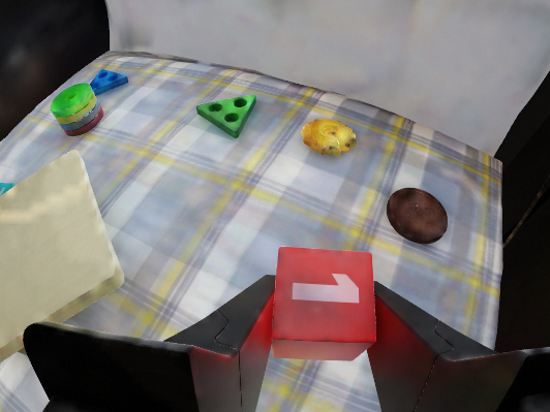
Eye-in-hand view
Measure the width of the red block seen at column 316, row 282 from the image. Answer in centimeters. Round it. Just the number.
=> 3
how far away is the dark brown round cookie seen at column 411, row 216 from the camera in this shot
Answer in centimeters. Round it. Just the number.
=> 21
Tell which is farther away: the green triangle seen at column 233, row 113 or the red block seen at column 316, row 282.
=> green triangle
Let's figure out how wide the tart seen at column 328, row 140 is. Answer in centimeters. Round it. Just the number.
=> 4
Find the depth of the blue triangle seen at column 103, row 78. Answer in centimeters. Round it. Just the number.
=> 29
